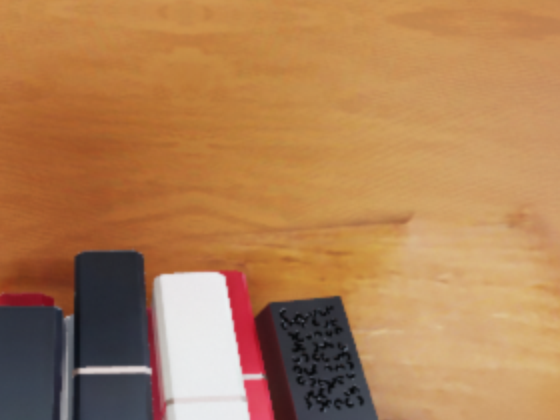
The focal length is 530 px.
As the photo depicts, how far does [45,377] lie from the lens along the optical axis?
0.12 meters

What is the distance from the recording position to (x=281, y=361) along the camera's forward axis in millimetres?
163

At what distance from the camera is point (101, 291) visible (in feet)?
0.46

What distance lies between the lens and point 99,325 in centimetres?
13.4

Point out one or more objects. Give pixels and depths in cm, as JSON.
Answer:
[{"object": "black square lipstick", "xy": [13, 363], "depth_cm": 11.7}]

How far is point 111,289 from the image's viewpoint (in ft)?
0.46

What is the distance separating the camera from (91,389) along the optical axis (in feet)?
0.41

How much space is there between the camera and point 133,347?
13.4cm
